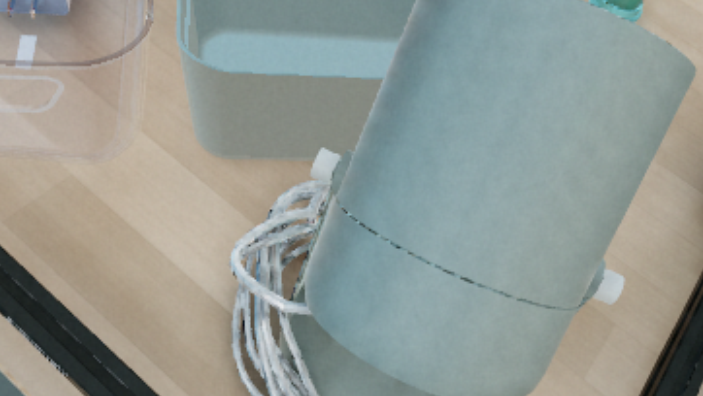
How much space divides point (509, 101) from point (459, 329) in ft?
0.25

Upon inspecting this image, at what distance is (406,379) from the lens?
0.730ft

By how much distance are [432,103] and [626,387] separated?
232 millimetres

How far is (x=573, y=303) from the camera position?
232 millimetres

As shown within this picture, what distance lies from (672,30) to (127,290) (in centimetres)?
47.9

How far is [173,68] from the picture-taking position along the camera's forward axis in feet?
1.38

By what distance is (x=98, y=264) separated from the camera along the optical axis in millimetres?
340

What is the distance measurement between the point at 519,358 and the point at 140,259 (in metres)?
0.21

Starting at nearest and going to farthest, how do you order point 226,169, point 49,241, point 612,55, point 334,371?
1. point 612,55
2. point 334,371
3. point 49,241
4. point 226,169

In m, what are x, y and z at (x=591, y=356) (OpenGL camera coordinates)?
(0.136, -0.090, -0.361)

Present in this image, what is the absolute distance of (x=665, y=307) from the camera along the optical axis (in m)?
0.39

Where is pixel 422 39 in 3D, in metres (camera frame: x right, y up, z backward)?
(0.025, 0.055, -0.225)

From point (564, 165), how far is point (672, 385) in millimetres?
200

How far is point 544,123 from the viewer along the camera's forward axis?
0.662 feet

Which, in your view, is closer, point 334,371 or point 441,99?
point 441,99

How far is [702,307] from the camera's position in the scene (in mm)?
367

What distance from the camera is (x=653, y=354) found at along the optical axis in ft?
1.21

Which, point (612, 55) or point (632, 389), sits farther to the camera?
point (632, 389)

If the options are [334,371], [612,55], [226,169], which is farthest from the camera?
[226,169]

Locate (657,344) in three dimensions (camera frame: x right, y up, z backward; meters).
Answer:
(0.179, -0.086, -0.372)

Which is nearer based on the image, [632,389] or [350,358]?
[350,358]

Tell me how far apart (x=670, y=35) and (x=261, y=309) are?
1.432ft

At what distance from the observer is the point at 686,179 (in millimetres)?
449
